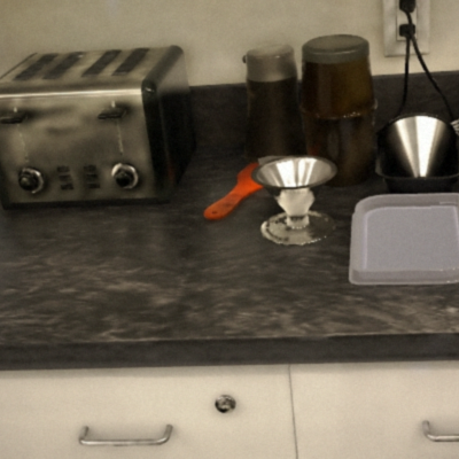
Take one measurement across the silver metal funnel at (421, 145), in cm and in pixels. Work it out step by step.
Physical size ≈ 9.7 cm
Opposite edges: (388, 122), (442, 160)
Size in pixels = sqrt((442 - 388)^2 + (160 - 122)^2) = 66 px
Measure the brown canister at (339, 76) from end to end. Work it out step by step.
Physical size ≈ 10.0 cm
Opposite edges: (301, 76), (371, 76)
Size in pixels = 371 - 301 = 70 px
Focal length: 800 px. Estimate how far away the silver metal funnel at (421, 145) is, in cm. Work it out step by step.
Distance = focal length * physical size / size in pixels = 800 * 9.7 / 66 = 117.6 cm
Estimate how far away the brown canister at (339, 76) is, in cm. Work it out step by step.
Distance = focal length * physical size / size in pixels = 800 * 10.0 / 70 = 114.3 cm
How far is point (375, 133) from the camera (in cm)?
137.3
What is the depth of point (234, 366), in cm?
89.6
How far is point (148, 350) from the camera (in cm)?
88.2
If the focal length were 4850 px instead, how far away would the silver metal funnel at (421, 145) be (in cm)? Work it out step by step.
Distance = focal length * physical size / size in pixels = 4850 * 9.7 / 66 = 712.8 cm
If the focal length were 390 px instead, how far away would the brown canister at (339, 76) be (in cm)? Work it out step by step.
Distance = focal length * physical size / size in pixels = 390 * 10.0 / 70 = 55.7 cm
